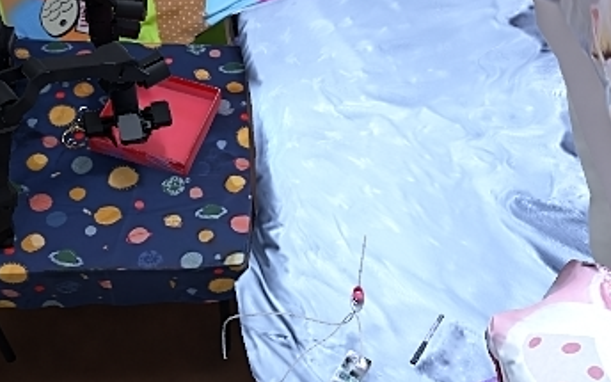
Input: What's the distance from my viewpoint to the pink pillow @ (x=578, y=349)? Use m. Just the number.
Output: 1.59
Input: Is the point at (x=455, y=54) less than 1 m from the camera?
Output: nope
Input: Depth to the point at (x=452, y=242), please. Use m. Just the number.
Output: 1.89
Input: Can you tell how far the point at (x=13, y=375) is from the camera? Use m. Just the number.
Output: 2.25
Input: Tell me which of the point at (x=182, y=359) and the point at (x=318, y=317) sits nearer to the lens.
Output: point at (x=318, y=317)
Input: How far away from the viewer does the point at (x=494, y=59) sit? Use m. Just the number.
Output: 2.14
